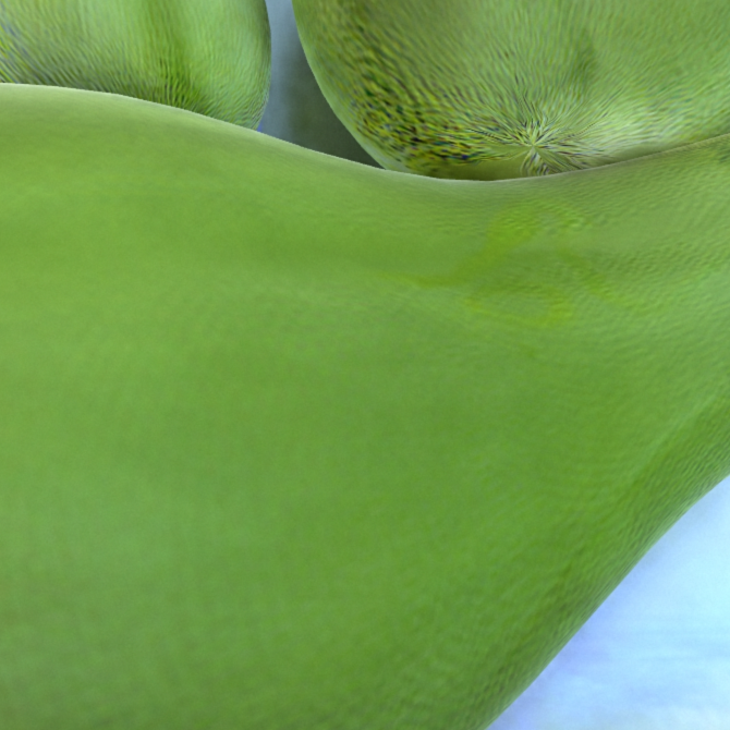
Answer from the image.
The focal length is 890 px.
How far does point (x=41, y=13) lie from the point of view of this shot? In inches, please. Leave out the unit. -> 3.4
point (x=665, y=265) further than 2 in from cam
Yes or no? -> yes
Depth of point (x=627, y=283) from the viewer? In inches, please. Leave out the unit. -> 2.8
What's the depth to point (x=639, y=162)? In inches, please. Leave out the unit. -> 3.2
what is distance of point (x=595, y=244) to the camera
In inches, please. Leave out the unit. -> 2.9
